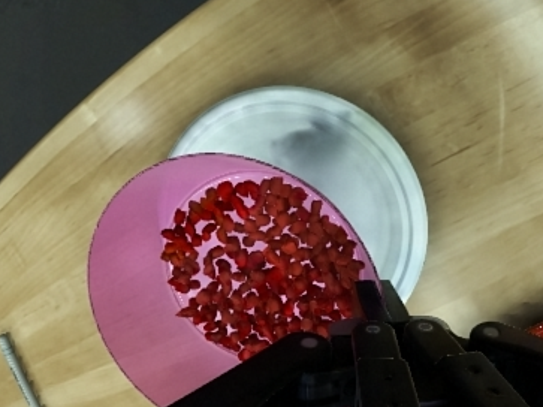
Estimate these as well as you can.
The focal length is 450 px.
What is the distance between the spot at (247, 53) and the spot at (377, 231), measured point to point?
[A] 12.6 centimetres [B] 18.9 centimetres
[A]
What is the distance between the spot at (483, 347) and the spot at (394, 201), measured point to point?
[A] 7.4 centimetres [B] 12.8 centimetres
[B]
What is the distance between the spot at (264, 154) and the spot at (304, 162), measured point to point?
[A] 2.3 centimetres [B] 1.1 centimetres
[A]
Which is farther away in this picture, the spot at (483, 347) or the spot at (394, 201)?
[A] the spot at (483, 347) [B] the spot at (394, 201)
[B]
